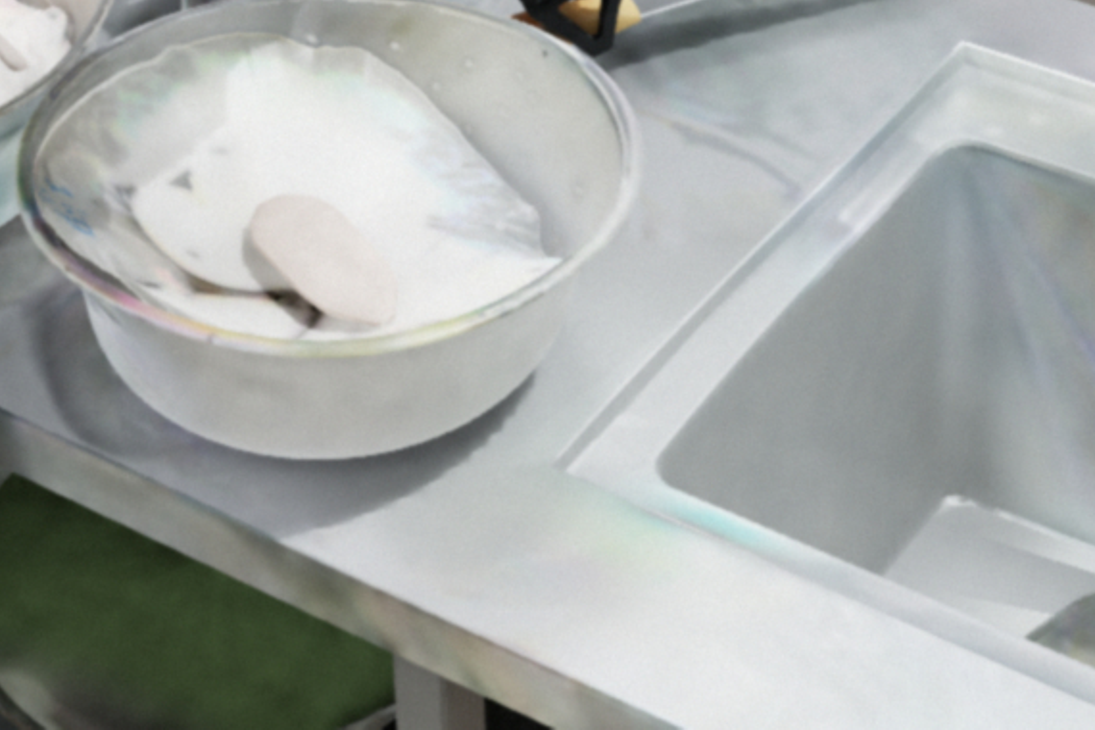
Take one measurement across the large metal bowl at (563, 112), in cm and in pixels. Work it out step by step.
Physical size ~ 31.5 cm
Edges: (25, 223), (624, 223)
Apparent size = 624 - 25 = 599 px
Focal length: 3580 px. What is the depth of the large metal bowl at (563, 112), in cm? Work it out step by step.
Depth = focal length * physical size / apparent size = 3580 * 31.5 / 599 = 188.3 cm
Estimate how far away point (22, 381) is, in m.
1.989
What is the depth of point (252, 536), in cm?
188.6
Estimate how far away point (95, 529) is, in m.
2.228
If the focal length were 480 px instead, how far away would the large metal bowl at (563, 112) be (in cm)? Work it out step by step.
Depth = focal length * physical size / apparent size = 480 * 31.5 / 599 = 25.2 cm
